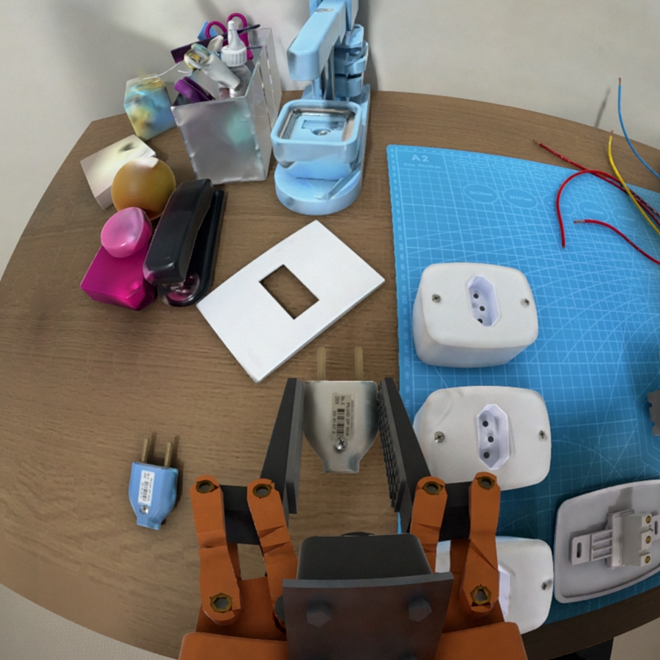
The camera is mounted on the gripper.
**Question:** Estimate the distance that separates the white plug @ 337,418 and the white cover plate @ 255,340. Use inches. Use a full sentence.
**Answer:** The white cover plate @ 255,340 lies at a distance from the white plug @ 337,418 of about 4.6 inches.

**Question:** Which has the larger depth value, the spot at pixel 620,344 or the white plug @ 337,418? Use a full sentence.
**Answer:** Of the spot at pixel 620,344 and the white plug @ 337,418, the one farther from the camera is the spot at pixel 620,344.

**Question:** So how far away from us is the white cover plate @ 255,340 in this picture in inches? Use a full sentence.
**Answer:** The z-distance from the camera to the white cover plate @ 255,340 is 10.5 inches.

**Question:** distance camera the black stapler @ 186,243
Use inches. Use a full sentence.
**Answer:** The distance from the camera to the black stapler @ 186,243 is 10.3 inches.

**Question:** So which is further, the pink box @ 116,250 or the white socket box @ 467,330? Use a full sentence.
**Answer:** Depth comparison of the pink box @ 116,250 and the white socket box @ 467,330: the farther is the pink box.

